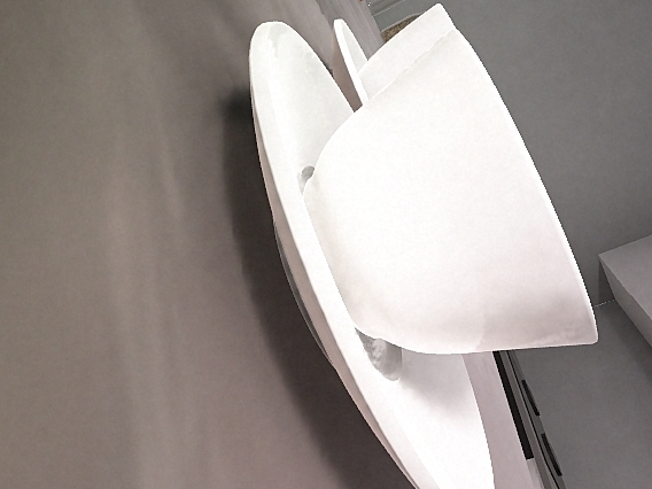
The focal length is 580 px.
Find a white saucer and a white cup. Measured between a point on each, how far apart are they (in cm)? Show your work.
White saucer: at (395, 390), depth ~ 15.4 cm
White cup: at (416, 268), depth ~ 13.0 cm
Difference in the image plane ~ 3.5 cm
Depth difference = 15.4 - 13.0 = 2.4 cm
Total distance = sqrt(difference in the image plane**2 + depth difference**2) = sqrt(3.5**2 + 2.4**2) = 4.2 cm
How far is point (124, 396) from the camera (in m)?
0.074
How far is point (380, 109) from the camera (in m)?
0.143
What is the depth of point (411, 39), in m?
0.295
